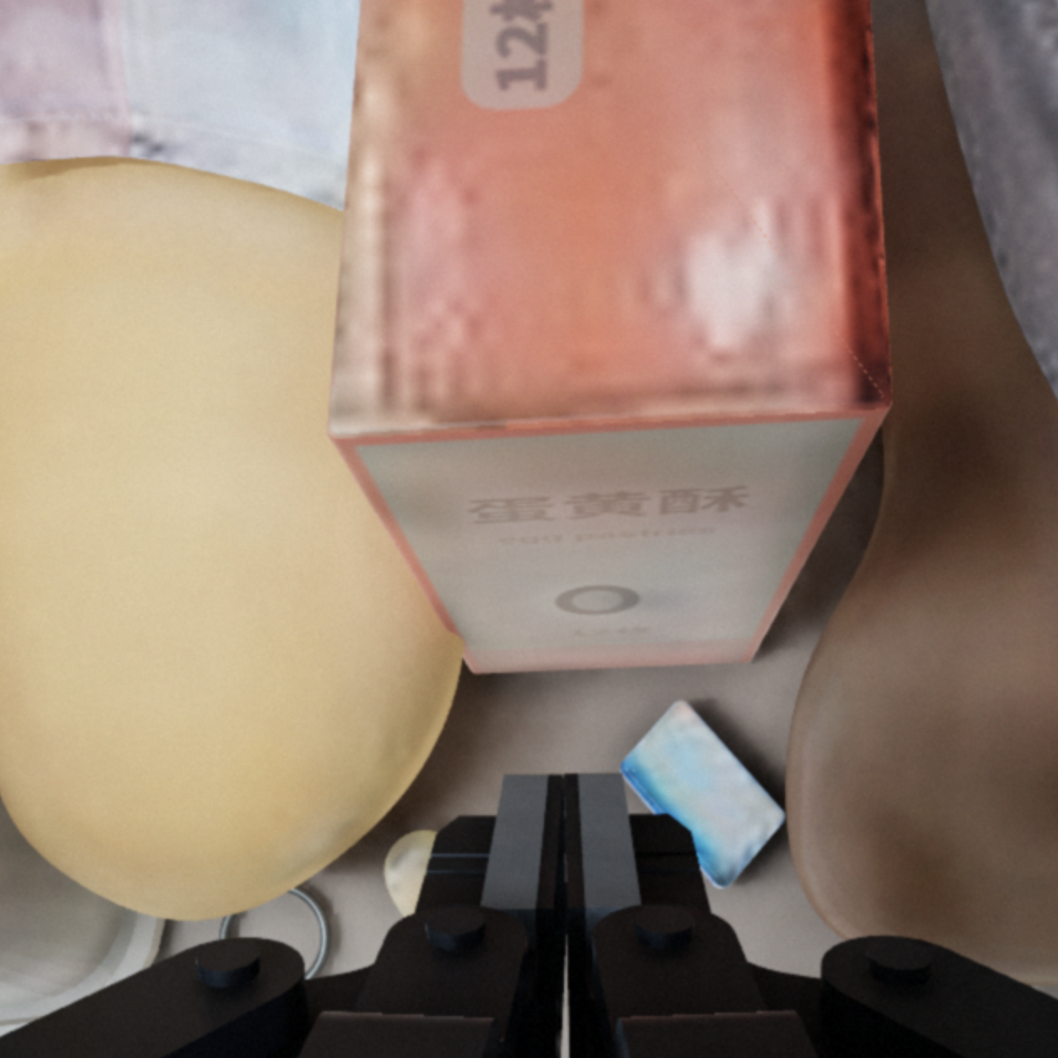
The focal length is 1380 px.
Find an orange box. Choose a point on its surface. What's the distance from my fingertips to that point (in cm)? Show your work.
Where the fingertips would meet: at (564, 877), depth ≈ 15.5 cm
Orange box: at (595, 149), depth ≈ 16.3 cm
Forward = object depth - fingertip depth = 16.3 - 15.5 = 0.8 cm
Right of the fingertips ≈ 0.4 cm
Down from the fingertips ≈ -8.4 cm
Straight-line distance = sqrt(forward^2 + right^2 + down^2) = sqrt(0.8^2 + 0.4^2 + (-8.4)^2) = 8.4 cm
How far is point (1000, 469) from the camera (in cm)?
23.9
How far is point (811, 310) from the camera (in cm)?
15.7
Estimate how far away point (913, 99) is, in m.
0.265
